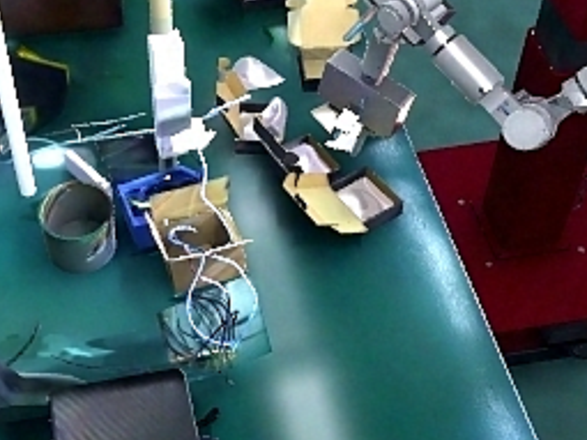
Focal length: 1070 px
1. Could you tell me the width of the grey tub at x=84, y=213?
a) 0.20 m
b) 0.12 m
b)
2. What distance separates the grey tub at x=84, y=213 from the camera?
a) 1.15 m
b) 1.90 m
b)
